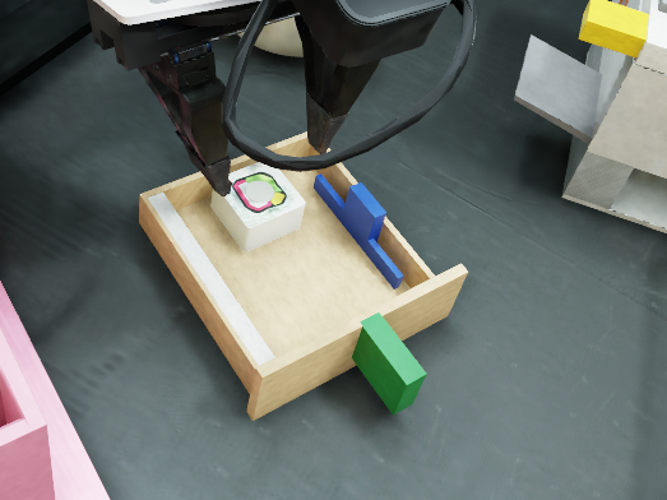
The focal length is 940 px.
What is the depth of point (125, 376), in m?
0.45
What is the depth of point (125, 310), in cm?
47.1
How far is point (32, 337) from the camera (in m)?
0.45
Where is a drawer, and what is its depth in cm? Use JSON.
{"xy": [378, 281], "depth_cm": 50.7}
